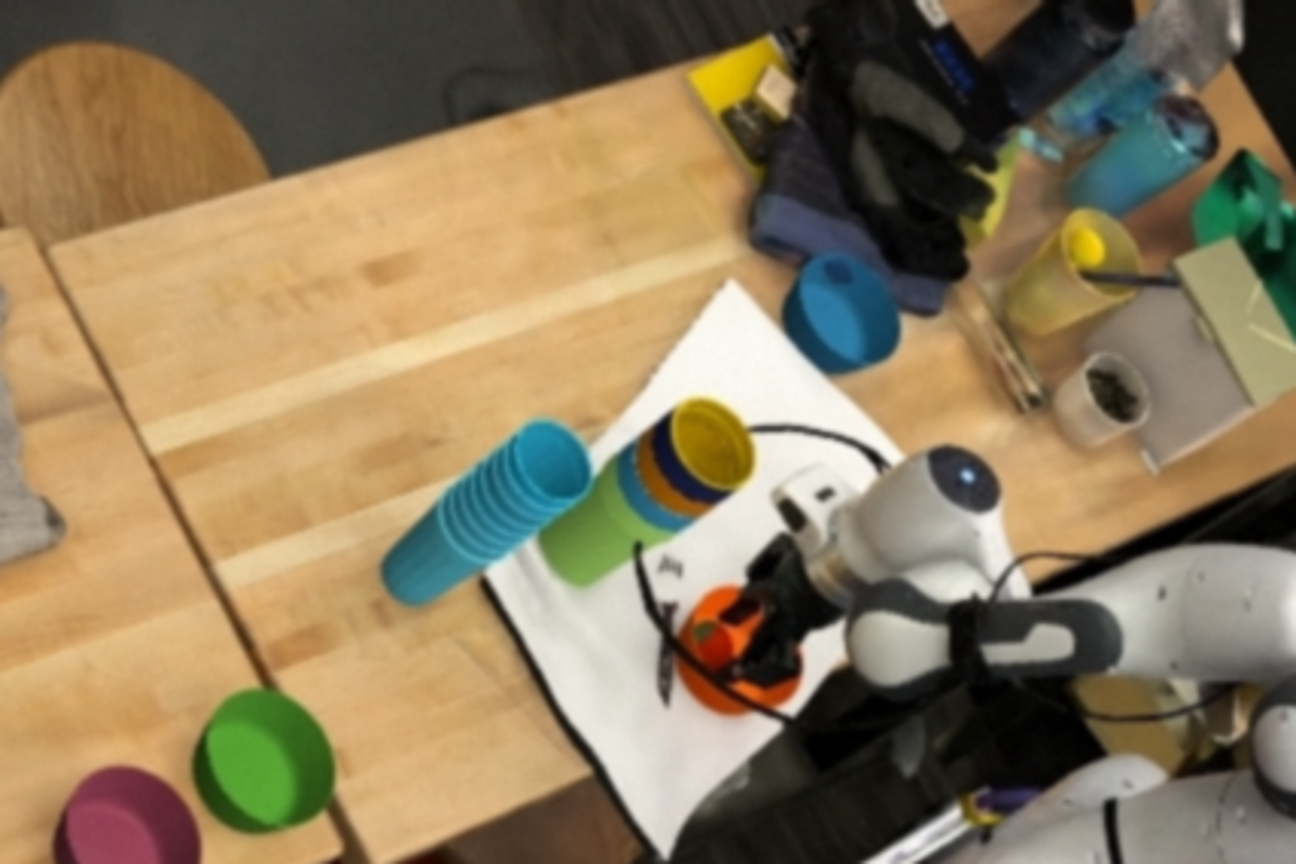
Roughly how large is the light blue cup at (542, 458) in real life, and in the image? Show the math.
Real span: about 7.6 cm
Edge pixels: (517, 433), (582, 498)
Span in the image = sqrt((582 - 517)^2 + (498 - 433)^2) = 92 px
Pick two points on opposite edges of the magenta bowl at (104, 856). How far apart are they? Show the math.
Real span: about 12.3 cm
Edge pixels: (51, 841), (200, 841)
Span in the image = 200 - 51 = 149 px
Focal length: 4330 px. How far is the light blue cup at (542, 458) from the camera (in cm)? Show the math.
Distance from the camera = focal length * real span / span in the image = 4330 * 7.6 / 92 = 357.7 cm
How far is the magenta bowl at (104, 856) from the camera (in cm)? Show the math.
Distance from the camera = focal length * real span / span in the image = 4330 * 12.3 / 149 = 357.4 cm
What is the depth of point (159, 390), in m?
3.650
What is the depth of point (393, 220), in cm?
388.6
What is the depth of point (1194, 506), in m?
4.336
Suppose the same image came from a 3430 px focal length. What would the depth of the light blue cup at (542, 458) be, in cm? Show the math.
Distance from the camera = focal length * real span / span in the image = 3430 * 7.6 / 92 = 283.3 cm
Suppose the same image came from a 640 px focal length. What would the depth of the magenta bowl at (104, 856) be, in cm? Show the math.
Distance from the camera = focal length * real span / span in the image = 640 * 12.3 / 149 = 52.8 cm
